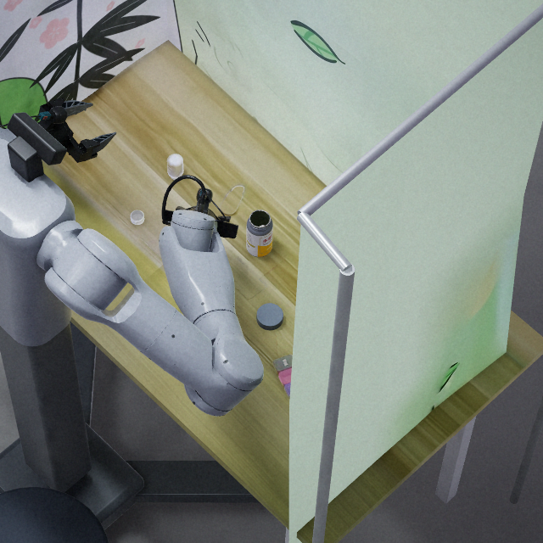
<question>Taking depth into account, what's the distance between the small white bottle at column 176, row 170 and the grey screw cap at column 273, row 311? In centimeters, please. Round it. Write numbers in words.</question>
<answer>Thirty-seven centimetres</answer>
<question>From where this photo was taken, how far away is the grey screw cap at column 273, row 311? In centimeters, please. Round it. Write numbers in words.</question>
<answer>Three hundred fifty-five centimetres</answer>
<question>Find which of the spot at pixel column 529, row 46 and the small white bottle at column 176, row 170 lies farther from the camera.</question>
<answer>The small white bottle at column 176, row 170</answer>
<question>Which is closer to the camera if you compare the spot at pixel column 60, row 275 and the spot at pixel column 362, row 149?</question>
<answer>The spot at pixel column 60, row 275</answer>
<question>From where the camera stands, is the spot at pixel column 411, row 216 or the spot at pixel column 418, row 370 closer?</question>
<answer>The spot at pixel column 411, row 216</answer>
